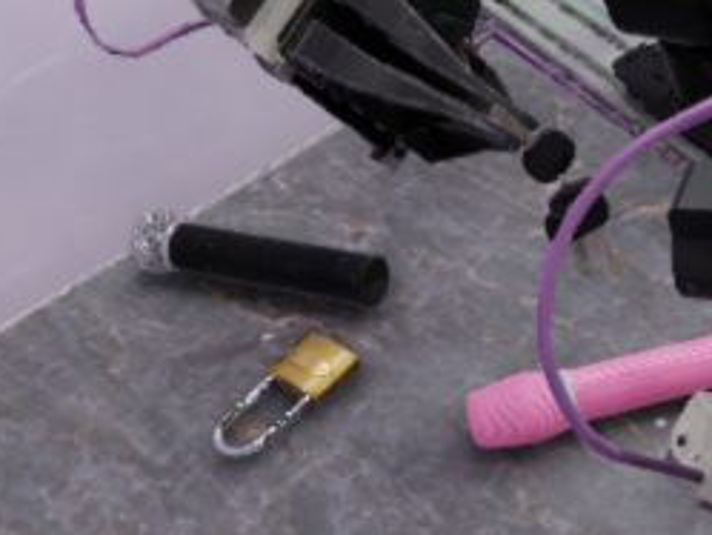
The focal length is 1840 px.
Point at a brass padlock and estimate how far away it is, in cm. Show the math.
Position in the image: (327, 367)
Edge pixels: (220, 451), (337, 346)
Size in pixels = sqrt((337 - 220)^2 + (451 - 346)^2) = 157 px
True size: about 11.4 cm
Distance from the camera = focal length * true size / size in pixels = 1840 * 11.4 / 157 = 133.6 cm
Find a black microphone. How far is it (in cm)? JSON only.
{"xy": [338, 276], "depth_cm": 135.3}
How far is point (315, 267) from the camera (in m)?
1.365
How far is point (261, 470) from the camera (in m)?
1.283
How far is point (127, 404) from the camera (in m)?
1.387
